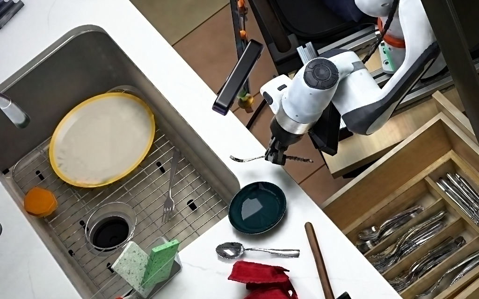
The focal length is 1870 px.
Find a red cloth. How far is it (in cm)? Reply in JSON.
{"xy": [261, 277], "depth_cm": 379.2}
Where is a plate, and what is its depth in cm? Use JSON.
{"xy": [81, 149], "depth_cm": 449.3}
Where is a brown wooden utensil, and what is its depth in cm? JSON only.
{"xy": [314, 244], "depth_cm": 384.0}
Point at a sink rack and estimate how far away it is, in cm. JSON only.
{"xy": [71, 253], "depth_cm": 433.2}
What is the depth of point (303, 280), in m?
3.815
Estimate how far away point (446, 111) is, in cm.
401.2
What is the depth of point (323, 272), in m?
3.795
